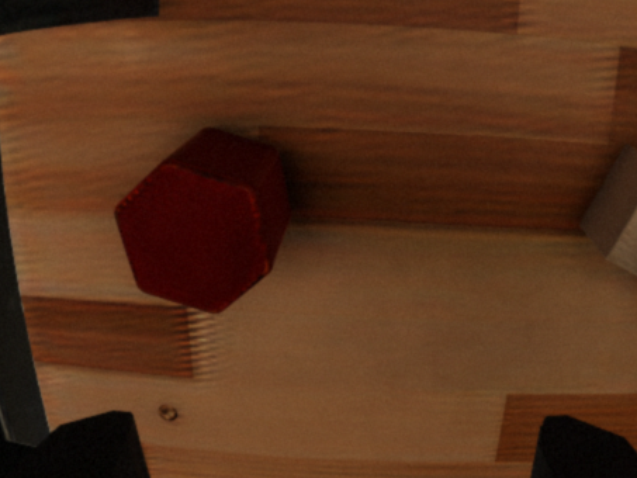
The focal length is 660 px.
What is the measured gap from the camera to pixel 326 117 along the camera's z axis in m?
0.191

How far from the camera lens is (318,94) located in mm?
189

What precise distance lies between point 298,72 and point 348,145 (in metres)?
0.026

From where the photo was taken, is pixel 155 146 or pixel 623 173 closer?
pixel 623 173

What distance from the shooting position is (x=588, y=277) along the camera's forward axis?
0.661 ft

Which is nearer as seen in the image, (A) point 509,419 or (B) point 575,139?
(B) point 575,139

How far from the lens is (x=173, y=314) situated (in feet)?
0.717

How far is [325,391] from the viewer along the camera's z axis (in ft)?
0.736

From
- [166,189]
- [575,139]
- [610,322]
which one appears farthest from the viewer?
[610,322]

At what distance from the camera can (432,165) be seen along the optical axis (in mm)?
193

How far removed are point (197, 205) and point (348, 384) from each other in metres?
0.094

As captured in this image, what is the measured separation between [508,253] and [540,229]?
0.50 inches

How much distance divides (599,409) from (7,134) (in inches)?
8.88

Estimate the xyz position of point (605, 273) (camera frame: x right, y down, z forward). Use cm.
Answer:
(9.2, 1.1, 20.0)

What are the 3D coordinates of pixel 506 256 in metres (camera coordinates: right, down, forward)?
(0.059, 0.006, 0.201)

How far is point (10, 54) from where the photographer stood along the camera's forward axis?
0.191 metres

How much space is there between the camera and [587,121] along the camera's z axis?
0.184 metres
